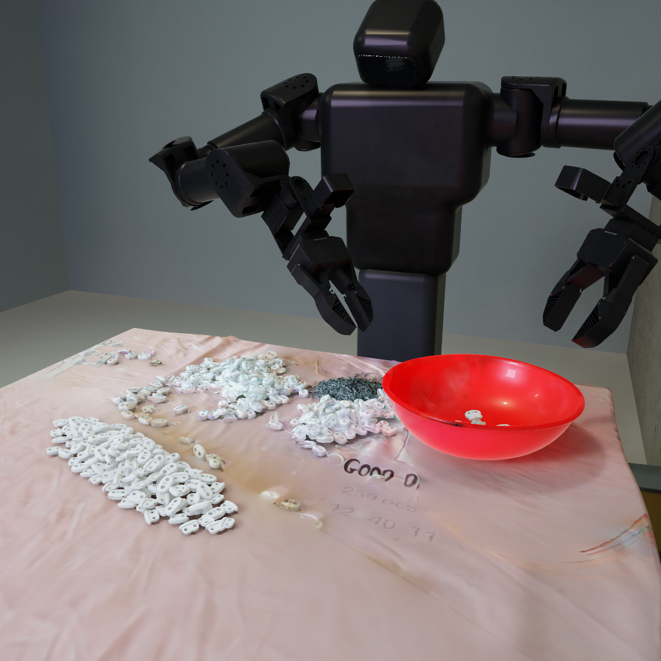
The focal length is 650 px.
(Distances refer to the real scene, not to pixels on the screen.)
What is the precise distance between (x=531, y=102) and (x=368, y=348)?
0.60m

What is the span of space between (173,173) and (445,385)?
614mm

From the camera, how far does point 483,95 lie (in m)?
1.22

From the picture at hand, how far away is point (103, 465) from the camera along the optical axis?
30.71 inches

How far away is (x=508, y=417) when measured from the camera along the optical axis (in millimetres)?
920

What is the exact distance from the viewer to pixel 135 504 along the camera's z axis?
0.71 m

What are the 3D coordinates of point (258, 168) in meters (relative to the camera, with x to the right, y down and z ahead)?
(-0.113, -0.253, 1.024)

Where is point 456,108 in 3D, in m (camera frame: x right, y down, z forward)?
(0.232, -0.410, 1.210)

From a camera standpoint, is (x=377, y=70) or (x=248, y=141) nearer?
(x=377, y=70)

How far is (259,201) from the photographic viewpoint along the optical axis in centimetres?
103.6

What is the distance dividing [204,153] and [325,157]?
242mm

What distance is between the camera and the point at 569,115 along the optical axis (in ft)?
3.85

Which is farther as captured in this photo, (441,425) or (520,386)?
(520,386)

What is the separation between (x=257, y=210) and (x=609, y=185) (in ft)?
1.74

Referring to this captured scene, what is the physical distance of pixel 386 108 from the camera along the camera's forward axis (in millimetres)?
1253

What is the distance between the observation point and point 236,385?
1002 millimetres

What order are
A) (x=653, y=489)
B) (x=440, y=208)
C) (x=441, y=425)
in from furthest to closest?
(x=653, y=489), (x=440, y=208), (x=441, y=425)

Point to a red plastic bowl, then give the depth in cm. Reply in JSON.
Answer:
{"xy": [540, 417], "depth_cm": 89.3}
